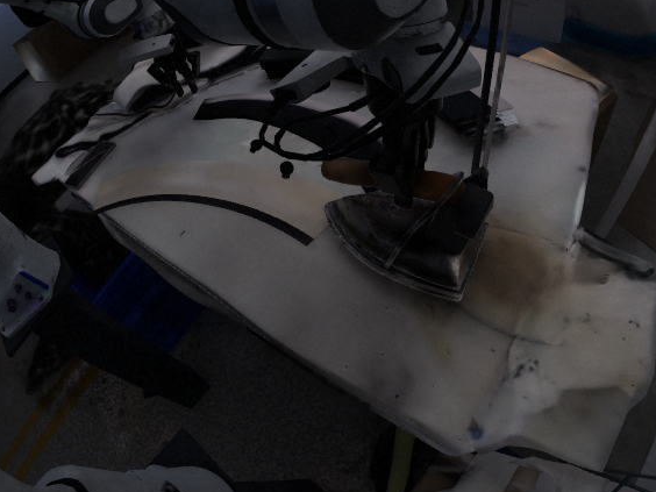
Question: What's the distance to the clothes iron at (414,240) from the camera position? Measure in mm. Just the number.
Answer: 461

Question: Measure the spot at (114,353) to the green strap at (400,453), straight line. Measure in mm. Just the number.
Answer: 745

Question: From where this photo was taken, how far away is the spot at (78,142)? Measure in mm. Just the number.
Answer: 911

